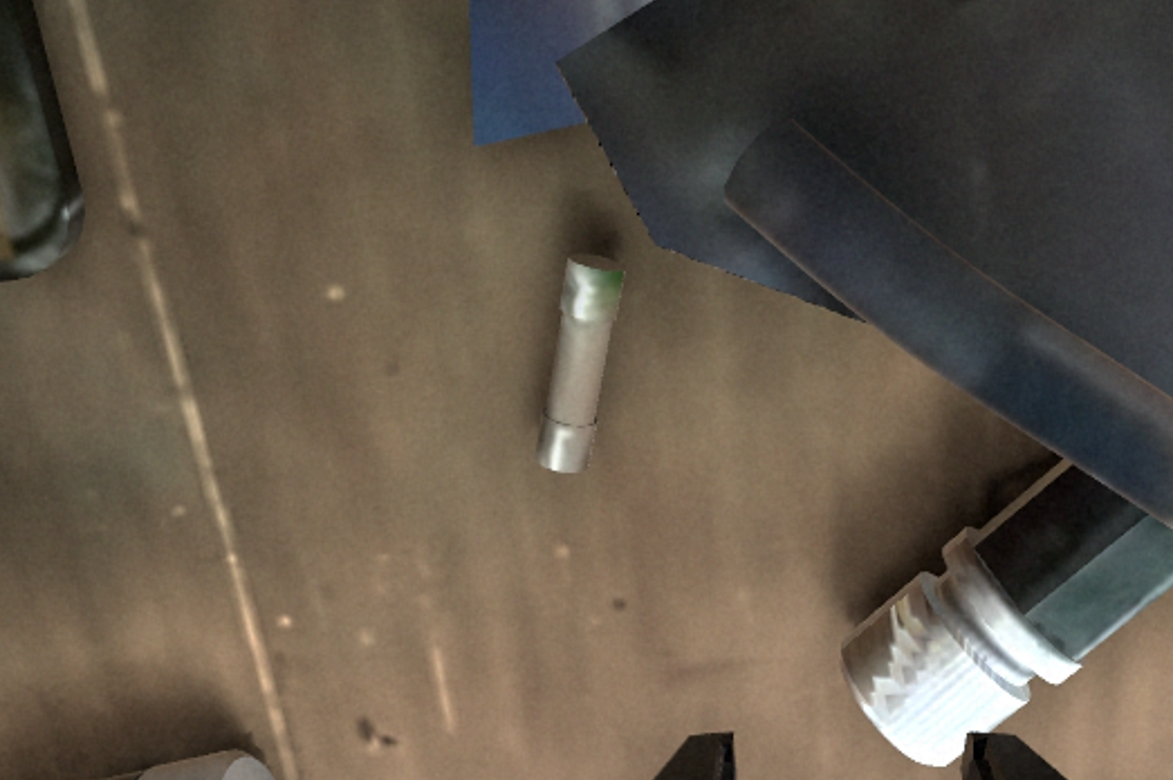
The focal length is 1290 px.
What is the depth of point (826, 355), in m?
0.122
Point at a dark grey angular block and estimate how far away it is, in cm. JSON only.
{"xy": [913, 104], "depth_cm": 6.9}
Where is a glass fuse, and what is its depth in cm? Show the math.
Pixel: (597, 301)
Edges: (561, 472), (598, 255)
Size in the image = √((598 - 561)² + (472 - 255)²) = 220 px
Actual size ≈ 2.0 cm
Depth = focal length × actual size / size in the image = 1290 × 2.0 / 220 = 11.7 cm
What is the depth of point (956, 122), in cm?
6.9
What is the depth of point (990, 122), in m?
0.069
